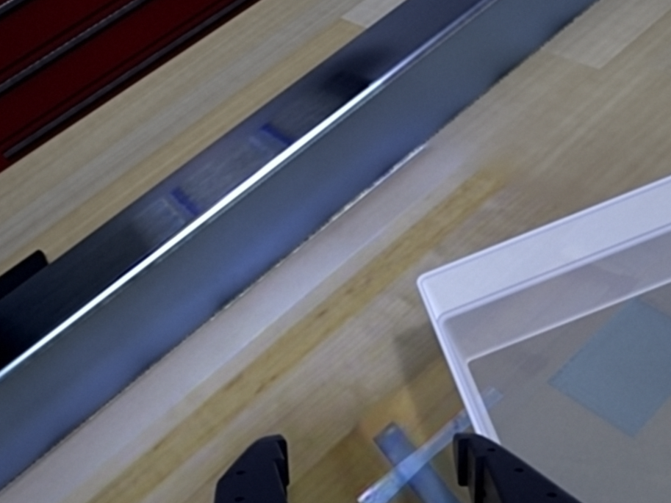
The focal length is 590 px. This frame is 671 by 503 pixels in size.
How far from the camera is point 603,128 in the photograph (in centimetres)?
29.3

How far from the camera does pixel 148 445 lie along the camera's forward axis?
10.46 inches

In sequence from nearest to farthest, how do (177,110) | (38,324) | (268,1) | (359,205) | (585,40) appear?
(38,324) → (359,205) → (585,40) → (177,110) → (268,1)

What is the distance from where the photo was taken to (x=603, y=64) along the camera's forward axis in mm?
325

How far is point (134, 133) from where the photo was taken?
465 mm

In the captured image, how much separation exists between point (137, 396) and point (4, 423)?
0.179 feet

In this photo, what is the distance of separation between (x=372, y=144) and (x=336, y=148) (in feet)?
0.077

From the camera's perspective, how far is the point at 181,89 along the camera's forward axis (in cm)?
48.5

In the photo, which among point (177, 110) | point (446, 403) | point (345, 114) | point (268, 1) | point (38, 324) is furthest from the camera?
point (268, 1)

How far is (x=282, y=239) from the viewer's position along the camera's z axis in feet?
1.006

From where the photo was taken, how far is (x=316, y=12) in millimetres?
492

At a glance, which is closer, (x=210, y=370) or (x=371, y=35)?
(x=210, y=370)

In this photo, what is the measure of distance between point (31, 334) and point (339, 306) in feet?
0.440

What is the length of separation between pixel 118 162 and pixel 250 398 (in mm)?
252

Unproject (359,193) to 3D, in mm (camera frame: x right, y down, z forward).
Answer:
(13, -31, 323)

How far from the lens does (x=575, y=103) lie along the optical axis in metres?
0.313

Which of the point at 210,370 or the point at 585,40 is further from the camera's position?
the point at 585,40

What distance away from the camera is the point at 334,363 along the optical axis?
259 millimetres

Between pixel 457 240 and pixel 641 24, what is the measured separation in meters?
0.180

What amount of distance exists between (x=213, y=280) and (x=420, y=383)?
11.7 cm

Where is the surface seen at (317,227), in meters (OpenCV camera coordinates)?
(-0.009, -0.013, 0.317)

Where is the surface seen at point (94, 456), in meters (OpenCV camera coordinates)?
(-0.110, 0.094, 0.273)
